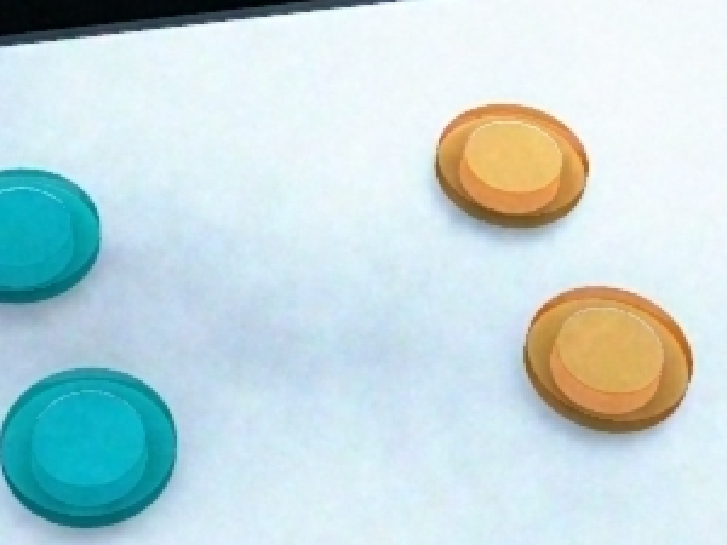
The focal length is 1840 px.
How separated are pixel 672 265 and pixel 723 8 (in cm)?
7.3

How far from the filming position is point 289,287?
0.33m

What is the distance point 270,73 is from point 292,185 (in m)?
0.03

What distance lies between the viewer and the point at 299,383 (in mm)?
316

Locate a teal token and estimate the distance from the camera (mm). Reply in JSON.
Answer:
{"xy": [10, 238], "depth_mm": 321}

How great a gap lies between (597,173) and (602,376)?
5.3 centimetres

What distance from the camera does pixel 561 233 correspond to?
13.50 inches

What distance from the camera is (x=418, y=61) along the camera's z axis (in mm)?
368

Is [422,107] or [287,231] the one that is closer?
[287,231]

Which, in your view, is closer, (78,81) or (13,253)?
(13,253)

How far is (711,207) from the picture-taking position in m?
0.35

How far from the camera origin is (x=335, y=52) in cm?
36.8

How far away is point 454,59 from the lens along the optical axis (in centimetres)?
37.0

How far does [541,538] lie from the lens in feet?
0.99

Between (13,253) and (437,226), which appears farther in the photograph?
(437,226)

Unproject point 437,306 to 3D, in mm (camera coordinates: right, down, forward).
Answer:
(13, 6, 329)

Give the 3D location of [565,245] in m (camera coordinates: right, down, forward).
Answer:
(0.037, -0.005, 0.341)

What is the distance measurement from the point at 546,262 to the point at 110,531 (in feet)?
0.31
